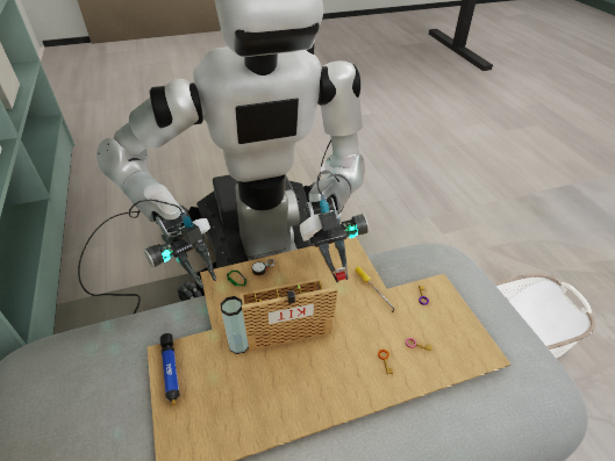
distance from camera to the pump @ (x=167, y=364)	2.7 feet
viewer distance to the wooden board @ (x=283, y=377)	2.8 feet
measured depth of the spot at (x=403, y=224)	5.7 feet
the spot at (x=97, y=360) range from camera	2.9 feet
